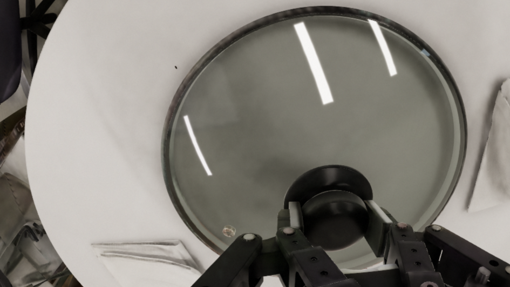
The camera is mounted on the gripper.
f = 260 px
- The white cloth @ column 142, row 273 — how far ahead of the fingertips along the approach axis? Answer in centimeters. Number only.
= 6.3
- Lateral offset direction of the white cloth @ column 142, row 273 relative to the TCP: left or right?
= left
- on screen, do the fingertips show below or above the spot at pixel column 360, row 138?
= below
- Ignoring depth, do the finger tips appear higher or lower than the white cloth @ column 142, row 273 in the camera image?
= higher
